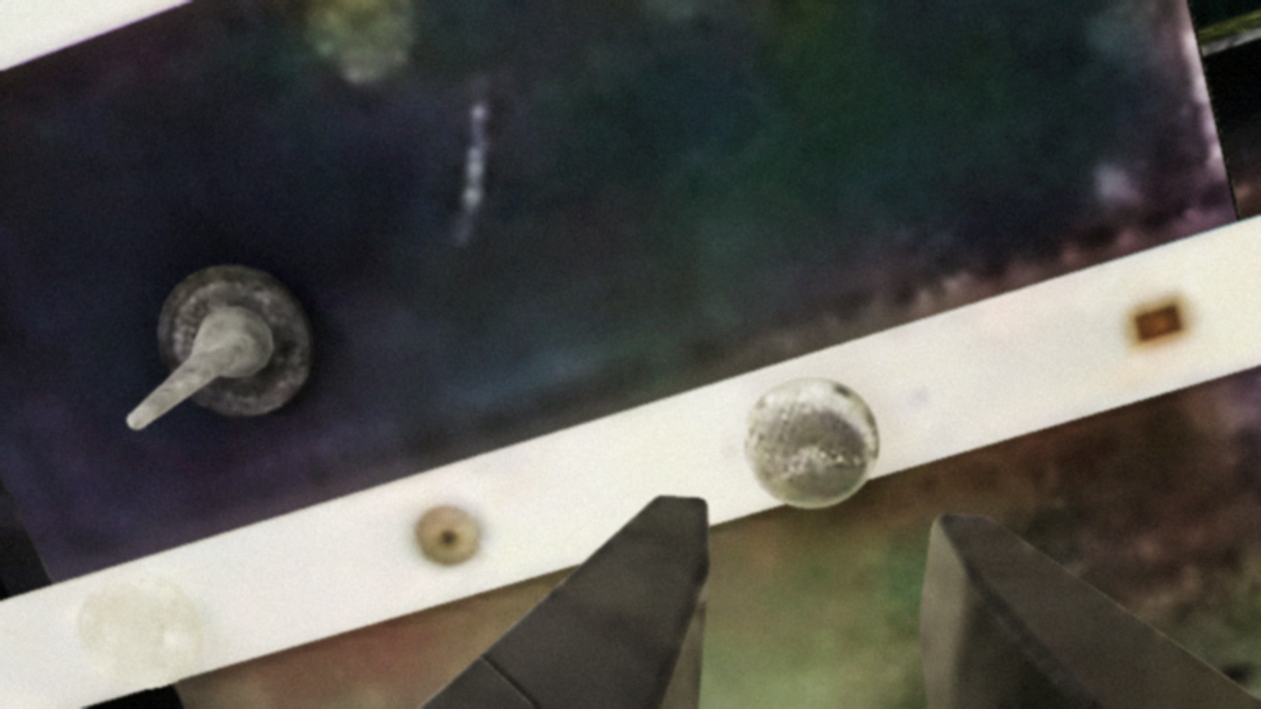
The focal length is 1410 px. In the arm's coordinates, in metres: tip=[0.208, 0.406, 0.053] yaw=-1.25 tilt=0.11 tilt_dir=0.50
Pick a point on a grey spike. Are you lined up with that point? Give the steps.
Grey spike: at (238, 360)
Going straight down, the gripper lands at: (788, 391)
Gap right in the image ≈ -0.061 m
Gap up in the image ≈ -0.001 m
Image right, in the arm's axes = (cos(yaw), sin(yaw)) = (cos(-1.25), sin(-1.25)) = (0.315, -0.949)
Image up, in the arm's axes = (-sin(yaw), cos(yaw)) = (0.949, 0.315)
Move = gap right · image right + gap up · image up = -0.061 · (0.315, -0.949) + (-0.001) · (0.949, 0.315) = (-0.020, 0.058) m
Target = tip + move = (0.208, 0.406) + (-0.020, 0.058) = (0.188, 0.464) m
Length of the move = √((-0.020)² + 0.058²) = 0.061 m
Lined up (within 0.02 m)? 0.061 ≥ 0.02, so no
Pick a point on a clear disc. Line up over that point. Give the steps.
Clear disc: at (802, 463)
Going straight down, the gripper lands at: (788, 391)
Gap right in the image ≈ 0.003 m
Gap up in the image ≈ -0.008 m
Image right, in the arm's axes = (cos(yaw), sin(yaw)) = (cos(-1.25), sin(-1.25)) = (0.315, -0.949)
Image up, in the arm's axes = (-sin(yaw), cos(yaw)) = (0.949, 0.315)
Move = gap right · image right + gap up · image up = 0.003 · (0.315, -0.949) + (-0.008) · (0.949, 0.315) = (-0.007, -0.005) m
Target = tip + move = (0.208, 0.406) + (-0.007, -0.005) = (0.201, 0.401) m
Length of the move = √((-0.007)² + (-0.005)²) = 0.009 m
Lined up before the move (within 0.02 m)? 0.009 < 0.02, so yes
